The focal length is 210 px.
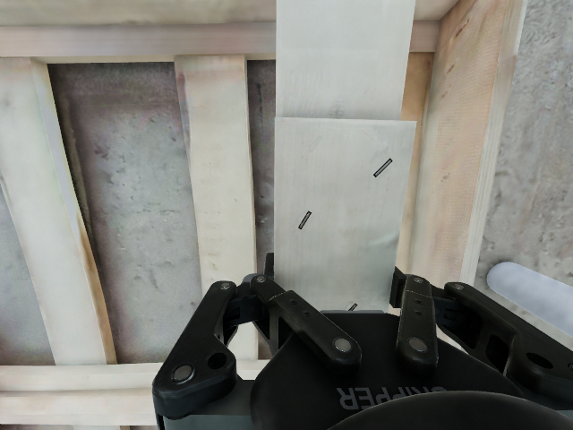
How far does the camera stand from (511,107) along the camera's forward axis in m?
0.29

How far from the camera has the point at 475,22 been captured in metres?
0.19

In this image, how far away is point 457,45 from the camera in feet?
0.69

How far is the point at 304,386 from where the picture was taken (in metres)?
0.06

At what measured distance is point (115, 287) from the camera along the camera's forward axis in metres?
0.35

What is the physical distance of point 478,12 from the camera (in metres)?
0.18

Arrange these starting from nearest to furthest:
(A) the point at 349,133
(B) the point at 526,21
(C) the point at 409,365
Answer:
(C) the point at 409,365 → (A) the point at 349,133 → (B) the point at 526,21

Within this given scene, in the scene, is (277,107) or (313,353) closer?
(313,353)

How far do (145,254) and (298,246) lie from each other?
324 millimetres

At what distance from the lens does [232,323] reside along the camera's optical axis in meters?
0.11

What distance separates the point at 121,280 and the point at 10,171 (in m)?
0.20

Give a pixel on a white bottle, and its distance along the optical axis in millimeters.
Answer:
(553, 296), 259 millimeters

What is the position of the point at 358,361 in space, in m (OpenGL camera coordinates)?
(0.022, -0.045, -0.064)

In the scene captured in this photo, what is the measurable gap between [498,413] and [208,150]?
29.4 cm

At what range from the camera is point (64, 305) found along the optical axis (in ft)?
1.03

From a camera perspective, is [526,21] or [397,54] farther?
[526,21]

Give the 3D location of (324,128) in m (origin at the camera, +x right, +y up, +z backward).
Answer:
(0.020, 0.046, -0.110)

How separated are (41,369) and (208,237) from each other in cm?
35.1
